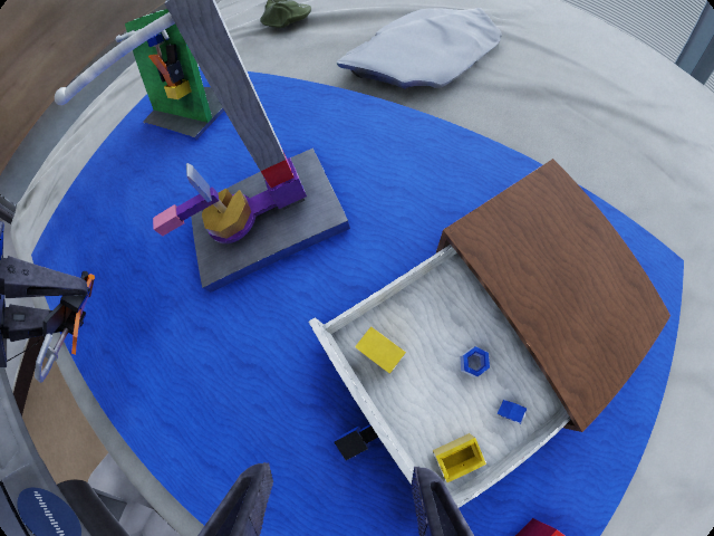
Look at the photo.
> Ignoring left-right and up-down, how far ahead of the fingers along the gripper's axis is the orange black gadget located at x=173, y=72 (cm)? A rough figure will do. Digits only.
26
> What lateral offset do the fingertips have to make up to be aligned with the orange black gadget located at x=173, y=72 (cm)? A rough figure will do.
23 to the left
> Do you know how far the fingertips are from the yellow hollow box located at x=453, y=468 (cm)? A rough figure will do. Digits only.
15
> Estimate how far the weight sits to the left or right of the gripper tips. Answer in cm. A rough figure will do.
13 to the left
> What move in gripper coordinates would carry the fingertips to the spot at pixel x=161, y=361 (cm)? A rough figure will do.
20 to the left, 6 down, 16 forward
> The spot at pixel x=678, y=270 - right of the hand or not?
yep
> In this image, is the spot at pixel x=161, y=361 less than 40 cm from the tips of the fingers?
yep
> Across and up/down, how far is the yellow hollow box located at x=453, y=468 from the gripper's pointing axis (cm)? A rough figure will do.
8 to the right, 10 down
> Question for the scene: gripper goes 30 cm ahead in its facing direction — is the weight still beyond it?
nope
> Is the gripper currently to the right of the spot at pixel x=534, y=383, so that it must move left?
nope
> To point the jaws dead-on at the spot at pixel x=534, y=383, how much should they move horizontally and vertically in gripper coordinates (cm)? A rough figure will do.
15 to the right, 5 down
